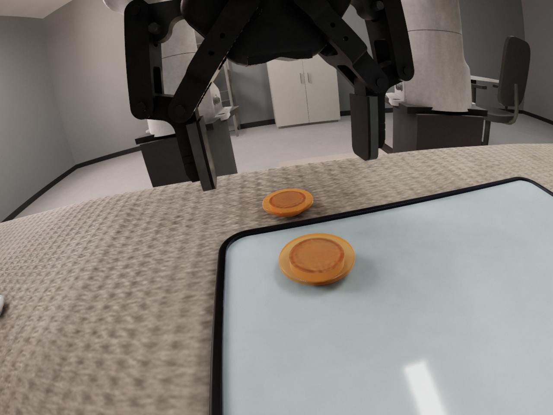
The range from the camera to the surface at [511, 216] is 109 millimetres.
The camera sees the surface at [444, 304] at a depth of 77 millimetres.
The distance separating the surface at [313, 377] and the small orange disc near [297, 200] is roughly 101 millimetres.
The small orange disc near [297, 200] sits 151 millimetres from the camera.
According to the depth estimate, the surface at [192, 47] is 410 millimetres from the camera.
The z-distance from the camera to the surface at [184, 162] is 129 millimetres.
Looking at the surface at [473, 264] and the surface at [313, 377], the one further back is the surface at [473, 264].
